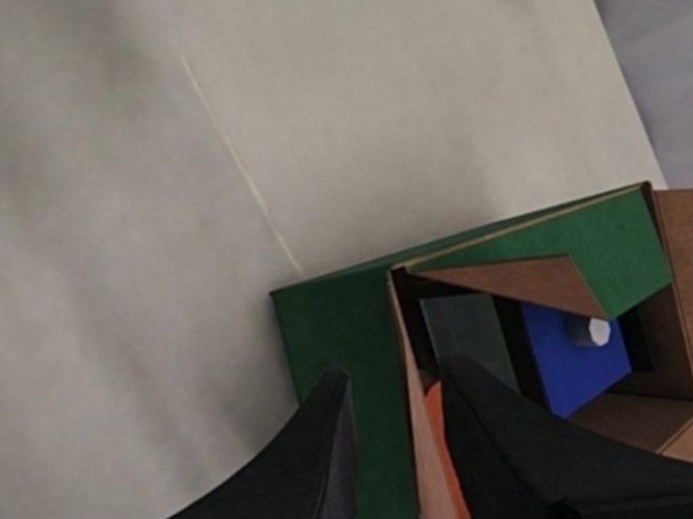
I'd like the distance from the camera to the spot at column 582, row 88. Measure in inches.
approx. 19.7 in

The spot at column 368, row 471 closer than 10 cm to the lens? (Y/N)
N

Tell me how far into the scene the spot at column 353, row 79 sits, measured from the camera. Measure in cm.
approx. 34.6 cm

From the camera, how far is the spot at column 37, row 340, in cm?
approx. 22.7 cm

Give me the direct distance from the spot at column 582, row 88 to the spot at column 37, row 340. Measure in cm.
approx. 53.6 cm

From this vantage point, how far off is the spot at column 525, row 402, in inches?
approx. 3.5 in

